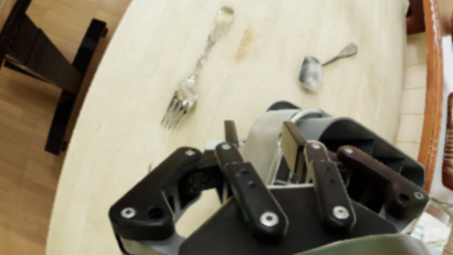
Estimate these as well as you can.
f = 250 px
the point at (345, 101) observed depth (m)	0.43
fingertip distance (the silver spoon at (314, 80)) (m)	0.24
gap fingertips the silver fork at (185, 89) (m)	0.15
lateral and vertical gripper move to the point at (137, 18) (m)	left by 0.13, up by 0.09
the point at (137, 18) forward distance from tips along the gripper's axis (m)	0.16
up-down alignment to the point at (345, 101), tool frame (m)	down by 0.05
